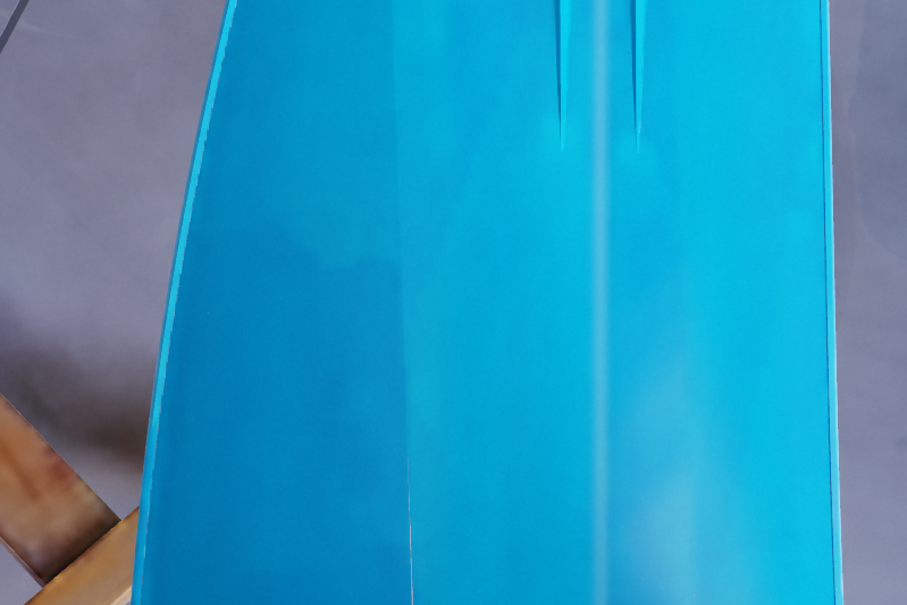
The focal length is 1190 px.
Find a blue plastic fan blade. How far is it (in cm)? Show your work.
Position in the image: (370, 201)
Opposite edges: (153, 387), (836, 387)
Apparent size = 836 - 153 = 683 px
Actual size ≈ 5.7 cm
Depth = focal length * actual size / apparent size = 1190 * 5.7 / 683 = 9.9 cm
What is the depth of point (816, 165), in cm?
10.1
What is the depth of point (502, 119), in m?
0.091
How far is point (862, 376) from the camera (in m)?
0.353
